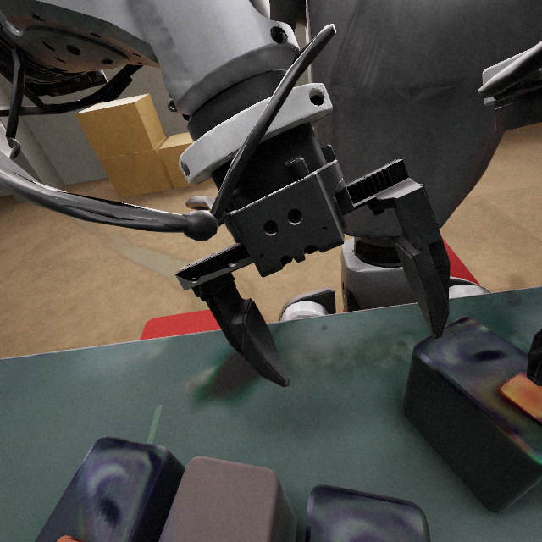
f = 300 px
what is distance of the spot at pixel (x=269, y=83) to the camera
I need it in mm. Answer: 108
How far apart are the spot at pixel (x=290, y=50) and the spot at pixel (x=269, y=83) in real space, point to point, in mm? Answer: 16
Please determine how far apart the spot at pixel (x=69, y=444) and the spot at pixel (x=206, y=452) are. I need it in mm. Answer: 142
Could you check if the spot at pixel (x=77, y=400) is closer to the camera than 500 millimeters? Write 1 for yes and 0 for no. Answer: 1
I want to know how far the spot at pixel (x=290, y=50) is from the camera. I need it in mm. Answer: 110
Verify: the spot at pixel (x=206, y=452) has smaller depth from the camera than the spot at pixel (x=519, y=463). Write 1 for yes and 0 for no. Answer: 0
